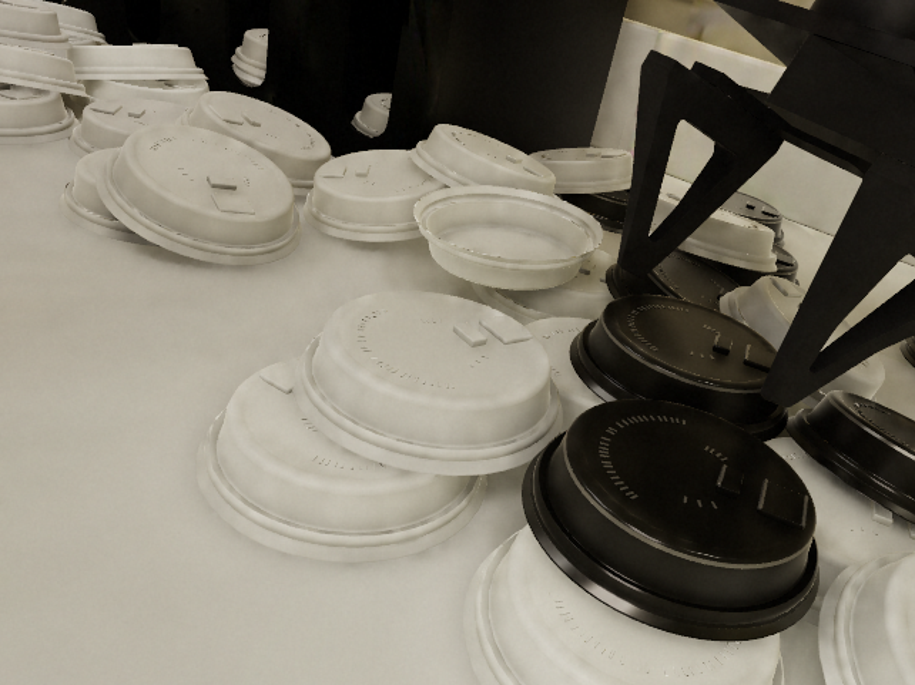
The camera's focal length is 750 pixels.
How wide is the black lid at (700,506), so I know how far to open the claw?
About 8.1 cm

Estimate depth: the black lid at (700,506).
About 18.9 cm

need distance the black lid at (700,506) to the white lid at (262,430)
About 11.8 cm

